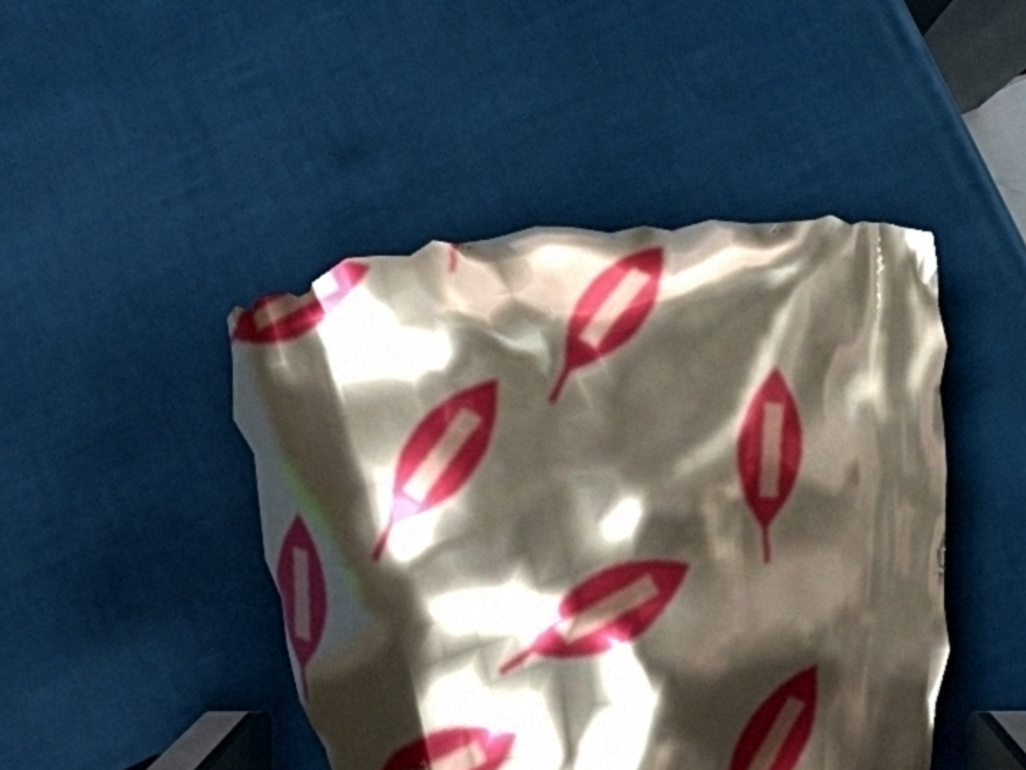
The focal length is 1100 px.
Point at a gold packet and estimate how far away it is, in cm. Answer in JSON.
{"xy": [497, 450], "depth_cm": 11.9}
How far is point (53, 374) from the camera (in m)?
0.15
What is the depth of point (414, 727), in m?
0.12
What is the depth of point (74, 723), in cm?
14.8
